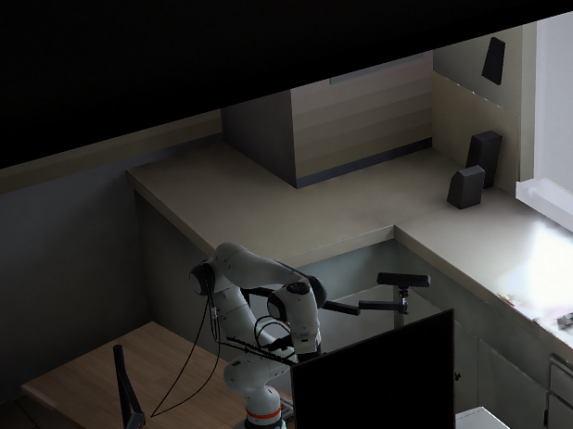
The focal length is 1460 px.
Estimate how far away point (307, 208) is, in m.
6.07
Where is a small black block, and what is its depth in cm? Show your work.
Position in the image: (464, 184)
Opposite edges: (462, 209), (468, 167)
Size in pixels = sqrt((468 - 462)**2 + (209 - 167)**2) = 42 px
Physical size ~ 17.7 cm
Distance = focal length * physical size / size in pixels = 1460 * 17.7 / 42 = 615.3 cm
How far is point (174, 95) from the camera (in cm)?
292.0
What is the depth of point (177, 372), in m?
5.35
